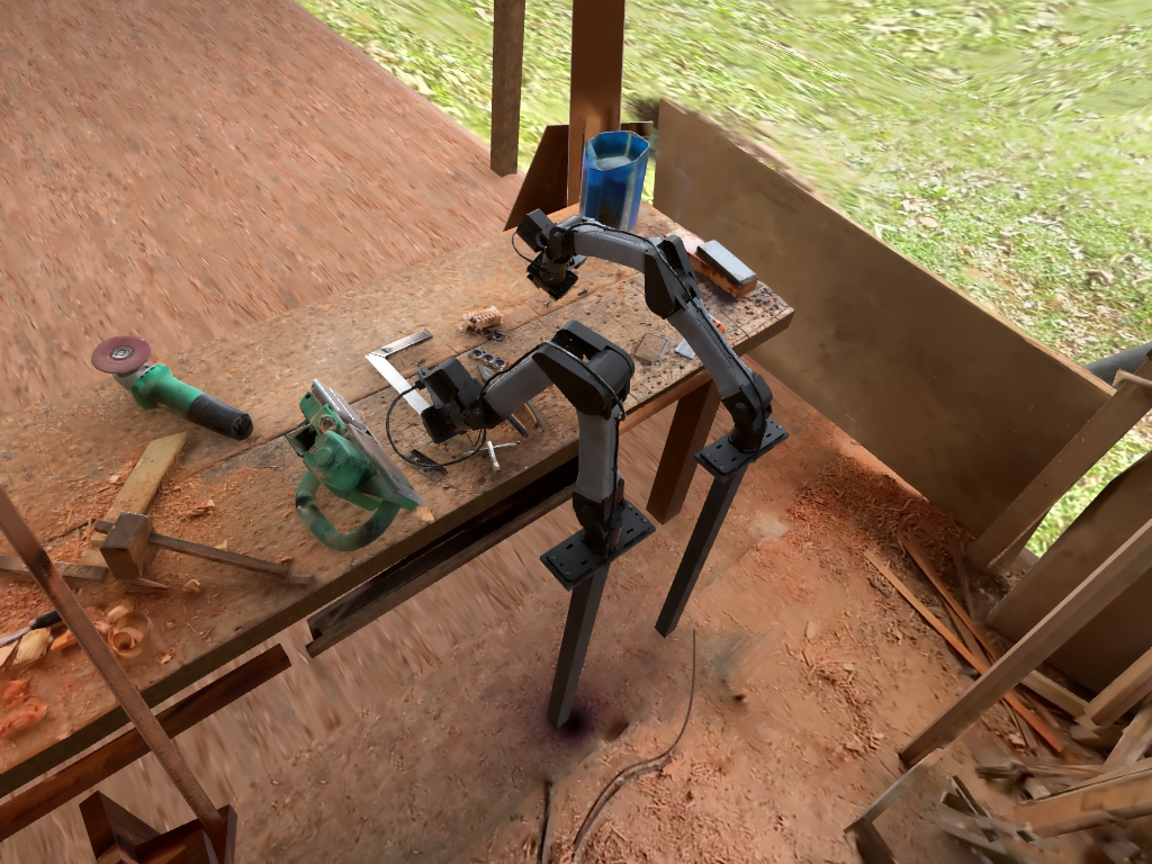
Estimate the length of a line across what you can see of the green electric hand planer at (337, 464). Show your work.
True size ≈ 17.6 cm
Opposite edges: (294, 498), (375, 436)
Apparent size = √((375 − 294)² + (498 − 436)²) = 102 px
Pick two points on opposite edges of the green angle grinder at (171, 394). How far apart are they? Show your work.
True size ≈ 31.5 cm
Opposite edges: (100, 343), (236, 440)
Apparent size = √((236 − 100)² + (440 − 343)²) = 167 px
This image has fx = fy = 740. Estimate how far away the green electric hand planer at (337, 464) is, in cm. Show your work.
Depth = focal length × true size ÷ apparent size = 740 × 17.6 ÷ 102 = 127.7 cm
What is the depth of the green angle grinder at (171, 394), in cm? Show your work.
Depth = focal length × true size ÷ apparent size = 740 × 31.5 ÷ 167 = 139.6 cm
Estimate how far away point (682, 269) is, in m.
1.414
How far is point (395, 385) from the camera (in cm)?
150.0
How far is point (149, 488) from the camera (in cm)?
129.6
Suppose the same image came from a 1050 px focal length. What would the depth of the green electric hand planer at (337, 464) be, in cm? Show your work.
Depth = focal length × true size ÷ apparent size = 1050 × 17.6 ÷ 102 = 181.2 cm
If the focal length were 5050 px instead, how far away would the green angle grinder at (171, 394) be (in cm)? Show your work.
Depth = focal length × true size ÷ apparent size = 5050 × 31.5 ÷ 167 = 952.5 cm
